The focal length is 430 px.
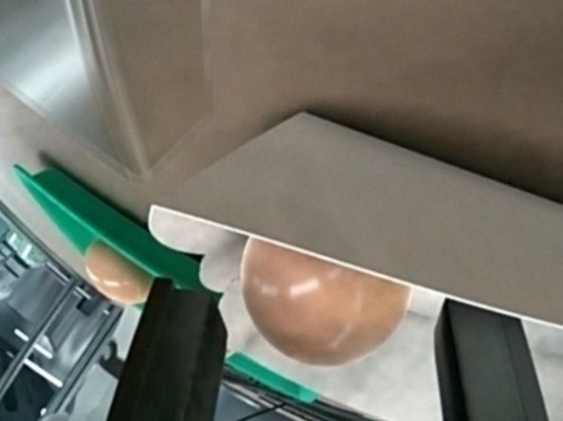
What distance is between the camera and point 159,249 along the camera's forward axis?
0.816 ft

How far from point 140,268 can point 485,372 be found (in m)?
0.250

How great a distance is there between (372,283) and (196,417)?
44mm

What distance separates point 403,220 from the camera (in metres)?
0.064

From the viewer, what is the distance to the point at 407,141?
0.282 feet

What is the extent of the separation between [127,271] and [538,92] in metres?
0.270

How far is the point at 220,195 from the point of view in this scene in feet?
0.229

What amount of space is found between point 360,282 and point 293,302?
1.3 cm

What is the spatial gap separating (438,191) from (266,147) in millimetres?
34

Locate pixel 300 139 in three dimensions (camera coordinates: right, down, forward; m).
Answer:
(0.004, -0.014, 0.085)

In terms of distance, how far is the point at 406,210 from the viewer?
0.066m

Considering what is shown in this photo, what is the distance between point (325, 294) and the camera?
0.079 metres

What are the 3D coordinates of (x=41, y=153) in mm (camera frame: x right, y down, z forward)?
(-177, -33, 278)

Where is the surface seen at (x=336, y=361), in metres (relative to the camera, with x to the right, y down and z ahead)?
(0.012, 0.035, 0.094)

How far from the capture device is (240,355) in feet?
1.656

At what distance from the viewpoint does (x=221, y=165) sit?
7.8 cm

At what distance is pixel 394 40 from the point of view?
6.7 cm

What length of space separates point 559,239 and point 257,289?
59 mm
